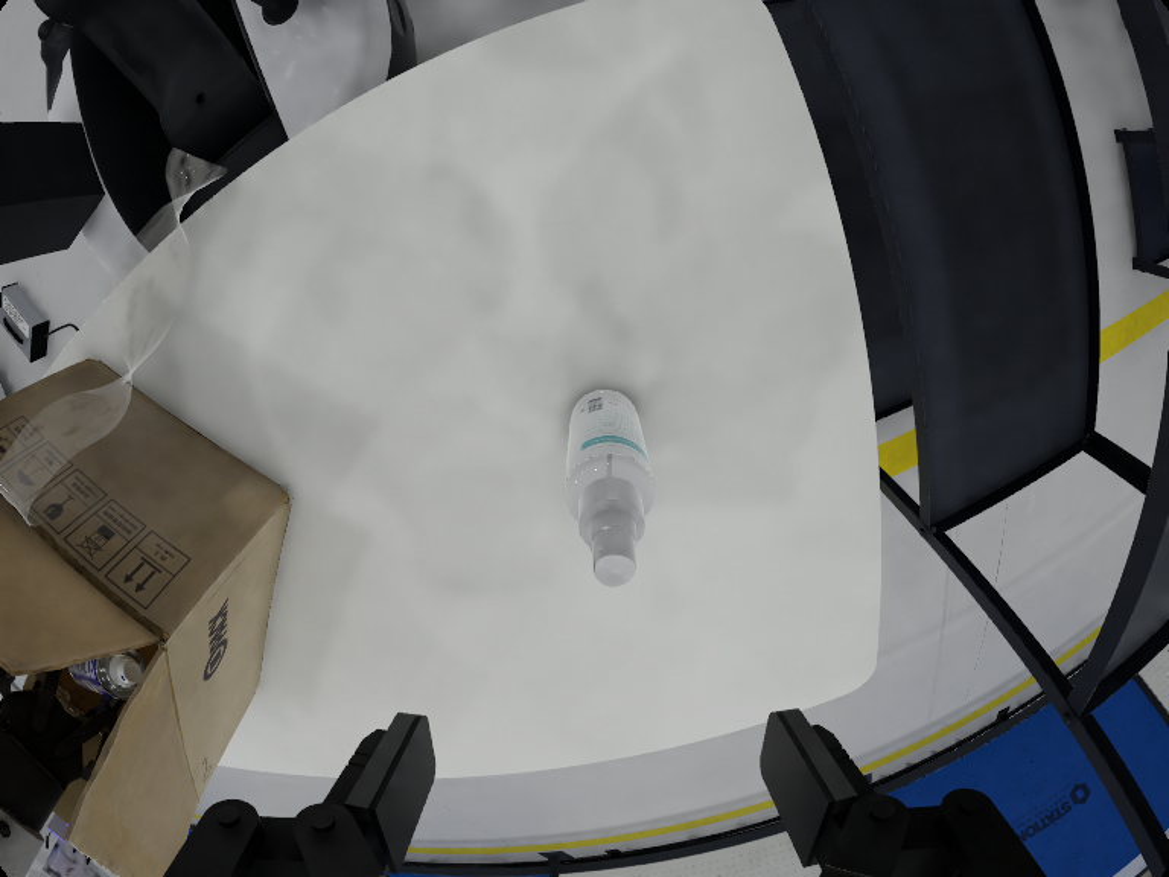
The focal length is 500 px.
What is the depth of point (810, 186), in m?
0.234
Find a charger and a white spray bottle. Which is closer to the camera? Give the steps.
Charger: pixel (29, 325), depth ≈ 74.0 cm
White spray bottle: pixel (603, 449), depth ≈ 20.9 cm
Comparison: 20.9 < 74.0
Closer: white spray bottle
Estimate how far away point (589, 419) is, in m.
0.246
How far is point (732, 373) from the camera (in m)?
0.280
